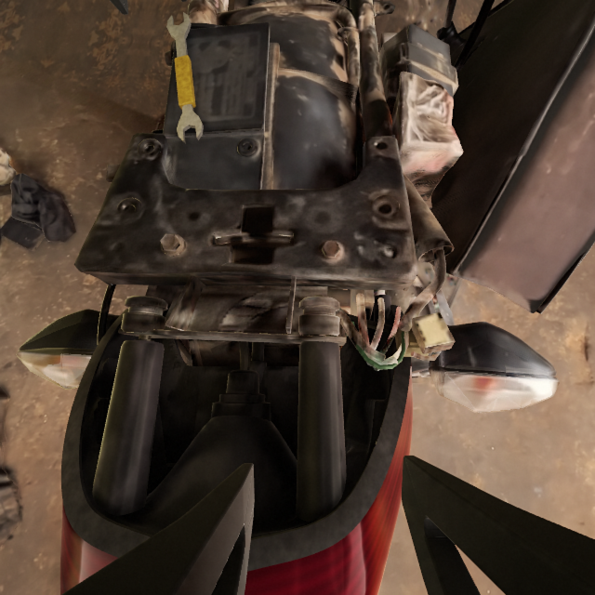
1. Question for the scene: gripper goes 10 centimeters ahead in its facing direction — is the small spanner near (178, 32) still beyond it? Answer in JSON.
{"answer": true}
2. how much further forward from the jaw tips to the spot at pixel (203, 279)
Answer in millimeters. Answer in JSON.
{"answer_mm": 110}
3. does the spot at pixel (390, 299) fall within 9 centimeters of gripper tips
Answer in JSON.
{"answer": false}
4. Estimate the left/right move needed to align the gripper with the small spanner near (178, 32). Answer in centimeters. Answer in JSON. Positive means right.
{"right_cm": -10.8}
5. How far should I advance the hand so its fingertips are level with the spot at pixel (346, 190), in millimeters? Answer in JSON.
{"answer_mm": 124}
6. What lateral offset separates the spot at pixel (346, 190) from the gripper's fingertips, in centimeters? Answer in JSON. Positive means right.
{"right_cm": 2.3}
